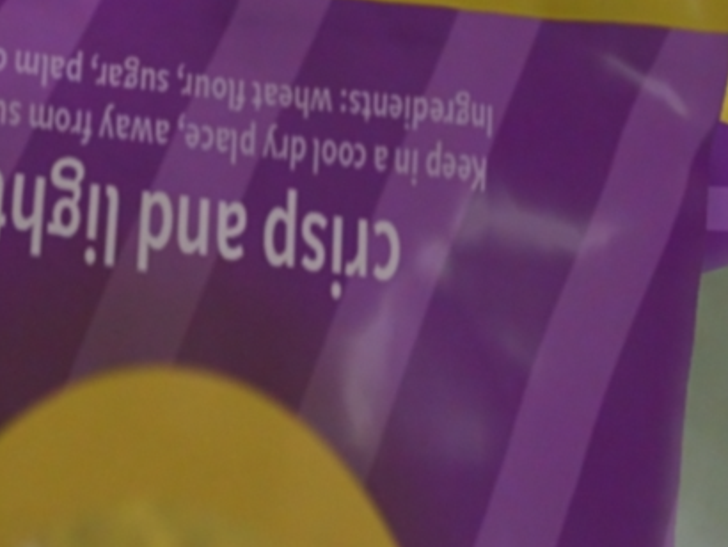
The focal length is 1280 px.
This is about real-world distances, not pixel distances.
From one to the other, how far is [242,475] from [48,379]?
13mm

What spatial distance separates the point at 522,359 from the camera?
85 millimetres

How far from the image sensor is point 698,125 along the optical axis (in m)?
0.094

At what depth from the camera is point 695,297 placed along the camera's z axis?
9.2 centimetres

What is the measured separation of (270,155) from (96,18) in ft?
0.054

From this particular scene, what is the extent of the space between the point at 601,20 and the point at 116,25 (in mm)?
35

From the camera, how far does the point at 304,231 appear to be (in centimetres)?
8.3

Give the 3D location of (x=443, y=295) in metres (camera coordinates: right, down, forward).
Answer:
(0.005, 0.001, 0.084)

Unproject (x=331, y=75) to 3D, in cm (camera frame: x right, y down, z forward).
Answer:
(-0.2, -1.4, 8.8)

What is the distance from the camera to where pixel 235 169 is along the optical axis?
0.276ft

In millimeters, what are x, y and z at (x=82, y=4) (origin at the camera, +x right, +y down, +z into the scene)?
(-20, -19, 89)

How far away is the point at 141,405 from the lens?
0.255 ft

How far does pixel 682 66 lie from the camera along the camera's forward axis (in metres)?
0.094

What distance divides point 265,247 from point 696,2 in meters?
0.037

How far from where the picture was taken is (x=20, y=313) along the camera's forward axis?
78 mm

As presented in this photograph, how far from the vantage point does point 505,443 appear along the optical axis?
0.083 meters
